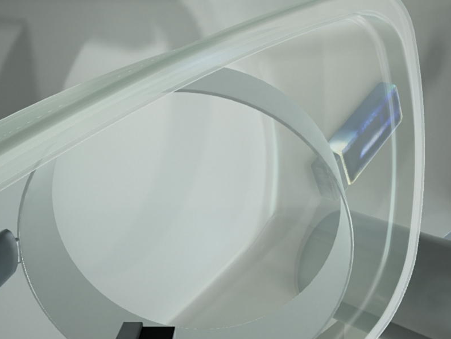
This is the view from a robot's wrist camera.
Move the end effector until it points at the surface at (240, 96) — how far in each direction, sideways and vertical?
[a] 24 mm right, 48 mm down
[b] 24 mm left, 48 mm up
[c] 24 mm left, 48 mm down
[d] 24 mm right, 48 mm up
Answer:
b
How far does the camera sit from the surface at (240, 96)?
[a] 115 mm
[b] 188 mm
[c] 71 mm
[d] 43 mm
Answer:
b
